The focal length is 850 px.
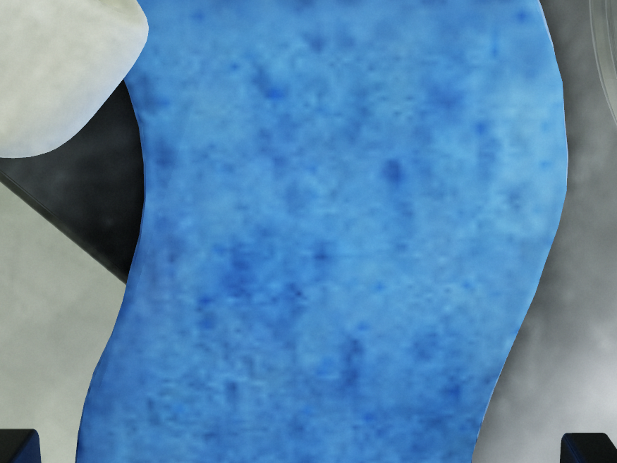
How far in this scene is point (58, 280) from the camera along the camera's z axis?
1.025 feet

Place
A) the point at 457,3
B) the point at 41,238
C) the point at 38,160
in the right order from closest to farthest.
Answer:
the point at 457,3 → the point at 38,160 → the point at 41,238

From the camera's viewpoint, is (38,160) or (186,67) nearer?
(186,67)

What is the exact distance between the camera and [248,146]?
5.26 inches

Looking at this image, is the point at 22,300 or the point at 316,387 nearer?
the point at 316,387

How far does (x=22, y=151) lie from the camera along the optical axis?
0.066 meters

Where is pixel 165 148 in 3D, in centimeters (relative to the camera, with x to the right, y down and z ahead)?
(-2.2, -1.3, 13.4)

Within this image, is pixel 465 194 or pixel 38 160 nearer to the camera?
pixel 465 194

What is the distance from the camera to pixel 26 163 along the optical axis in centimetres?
15.7

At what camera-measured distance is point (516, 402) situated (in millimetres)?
168

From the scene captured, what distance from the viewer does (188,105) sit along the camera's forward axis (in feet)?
0.435

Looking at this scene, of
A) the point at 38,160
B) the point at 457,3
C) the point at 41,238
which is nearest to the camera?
the point at 457,3

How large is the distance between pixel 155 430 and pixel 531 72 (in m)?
0.085

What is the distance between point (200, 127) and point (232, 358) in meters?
0.038

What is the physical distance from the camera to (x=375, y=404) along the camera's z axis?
14.3cm

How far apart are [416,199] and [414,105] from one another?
0.015 meters

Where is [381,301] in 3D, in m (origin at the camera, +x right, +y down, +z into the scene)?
(0.012, 0.012, 0.139)

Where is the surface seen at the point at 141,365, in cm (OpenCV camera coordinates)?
(-2.8, 2.2, 14.1)

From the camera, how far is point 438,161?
0.441ft

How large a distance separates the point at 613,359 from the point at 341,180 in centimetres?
7.1

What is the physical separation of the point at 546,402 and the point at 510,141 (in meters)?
0.061

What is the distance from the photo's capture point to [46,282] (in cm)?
31.2

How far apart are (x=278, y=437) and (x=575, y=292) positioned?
0.064 meters
